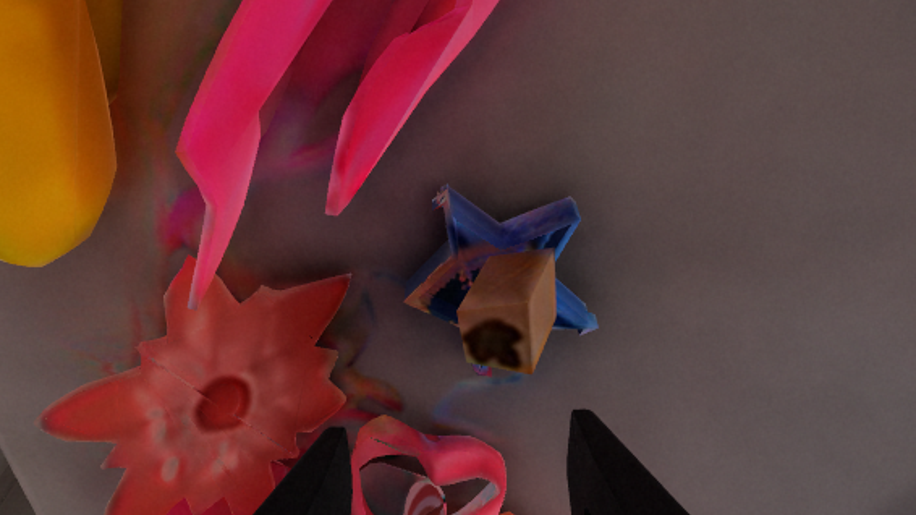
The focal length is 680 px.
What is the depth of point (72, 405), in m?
0.136
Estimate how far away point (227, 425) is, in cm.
16.1
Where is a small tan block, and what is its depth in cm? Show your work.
Location: (512, 300)
Opposite edges: (506, 254), (506, 368)
Size in the image = 368 − 254 = 114 px
Real size ≈ 2.5 cm
Distance = focal length × real size ÷ size in the image = 680 × 2.5 ÷ 114 = 14.9 cm
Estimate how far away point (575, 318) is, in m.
0.162
